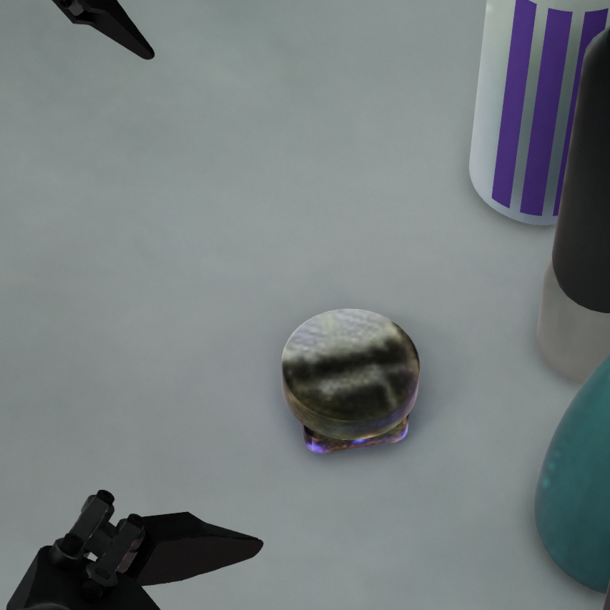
Looking from the camera, how much further away is the small jar at (x=337, y=384) than the surface at (x=217, y=534) in mm?
219
Depth-wise, the surface at (x=608, y=162) or the surface at (x=154, y=579): which comes first?
surface at (x=154, y=579)
Give an estimate of the distance between the surface at (x=154, y=579) and the small jar at (x=337, y=384). (in mm)
246
